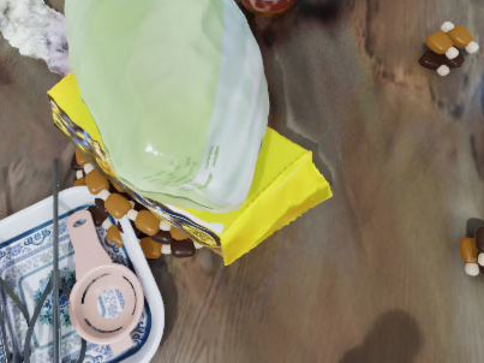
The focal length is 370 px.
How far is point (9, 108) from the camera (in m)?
0.371
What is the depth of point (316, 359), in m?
0.273
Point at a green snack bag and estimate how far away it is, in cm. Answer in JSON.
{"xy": [209, 115], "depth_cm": 19.8}
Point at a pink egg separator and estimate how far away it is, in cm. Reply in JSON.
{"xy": [90, 244], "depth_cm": 29.8}
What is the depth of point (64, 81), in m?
0.287
